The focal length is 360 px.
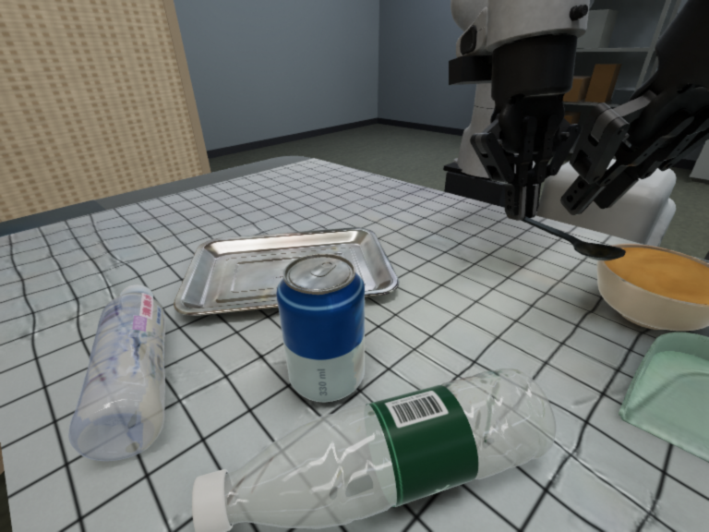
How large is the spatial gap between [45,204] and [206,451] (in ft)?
3.237

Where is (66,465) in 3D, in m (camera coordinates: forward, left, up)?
(0.261, 0.207, -0.144)

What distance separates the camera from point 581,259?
0.503m

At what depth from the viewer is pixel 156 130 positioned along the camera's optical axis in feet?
3.512

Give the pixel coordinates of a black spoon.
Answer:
(615,252)

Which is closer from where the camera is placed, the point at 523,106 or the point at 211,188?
the point at 523,106

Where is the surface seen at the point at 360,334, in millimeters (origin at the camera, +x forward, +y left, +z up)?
(284, -5, -54)

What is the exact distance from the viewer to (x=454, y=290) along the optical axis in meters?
0.442

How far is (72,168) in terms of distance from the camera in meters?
0.943

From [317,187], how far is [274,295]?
1.322 ft

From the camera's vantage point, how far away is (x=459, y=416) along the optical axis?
22.3 centimetres

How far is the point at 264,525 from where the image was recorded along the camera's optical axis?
0.226 meters

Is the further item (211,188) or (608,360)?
(211,188)

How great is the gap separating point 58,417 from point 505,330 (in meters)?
0.411

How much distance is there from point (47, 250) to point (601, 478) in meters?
0.717

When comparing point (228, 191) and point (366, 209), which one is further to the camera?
point (228, 191)

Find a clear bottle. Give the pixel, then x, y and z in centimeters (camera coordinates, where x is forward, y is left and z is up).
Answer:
(128,360), at (27.5, 17.1, -7.2)

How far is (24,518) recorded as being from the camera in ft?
0.759

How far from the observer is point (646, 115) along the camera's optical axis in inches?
9.55
